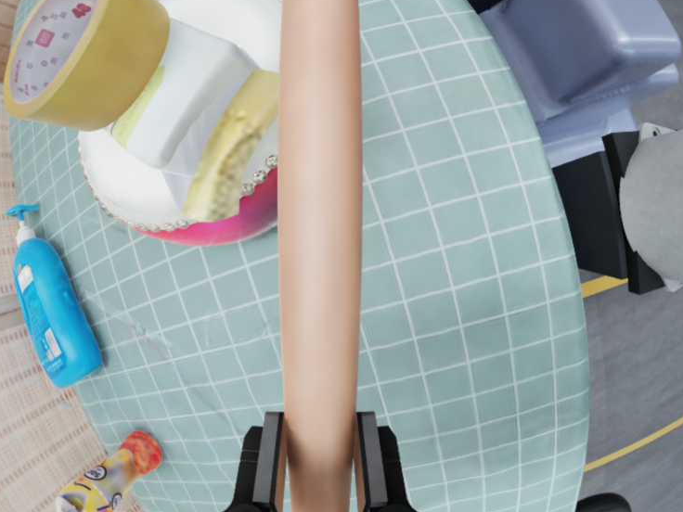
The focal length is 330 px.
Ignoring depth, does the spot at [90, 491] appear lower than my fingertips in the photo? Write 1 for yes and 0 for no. 1
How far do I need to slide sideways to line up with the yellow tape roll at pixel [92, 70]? 10.4 centimeters left
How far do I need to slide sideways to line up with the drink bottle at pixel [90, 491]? 27.7 centimeters left
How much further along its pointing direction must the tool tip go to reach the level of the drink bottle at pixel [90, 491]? around 4.5 centimeters
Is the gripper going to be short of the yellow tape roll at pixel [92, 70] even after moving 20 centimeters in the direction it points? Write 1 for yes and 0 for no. 0
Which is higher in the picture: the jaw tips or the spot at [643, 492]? the jaw tips
